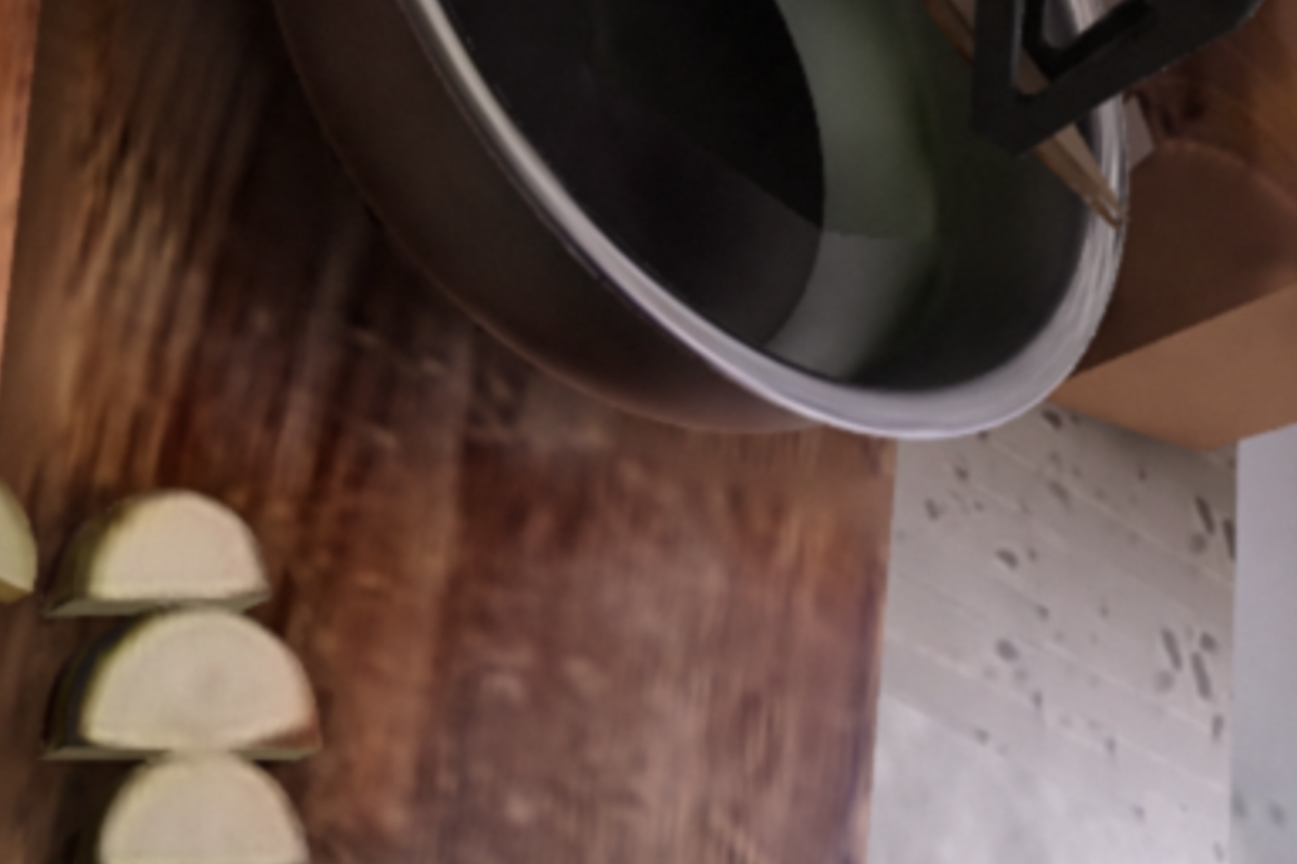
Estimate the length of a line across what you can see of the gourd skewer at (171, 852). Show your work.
Actual size ~ 4.6 cm
Opposite edges: (78, 860), (305, 841)
Size in pixels = sqrt((305 - 78)**2 + (860 - 841)**2) = 228 px
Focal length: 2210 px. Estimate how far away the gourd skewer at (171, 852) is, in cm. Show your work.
Depth = focal length * actual size / size in pixels = 2210 * 4.6 / 228 = 44.6 cm
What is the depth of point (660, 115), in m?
0.621
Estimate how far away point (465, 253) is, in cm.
49.8
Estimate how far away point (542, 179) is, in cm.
46.0
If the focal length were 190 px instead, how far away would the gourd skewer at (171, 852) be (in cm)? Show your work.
Depth = focal length * actual size / size in pixels = 190 * 4.6 / 228 = 3.8 cm
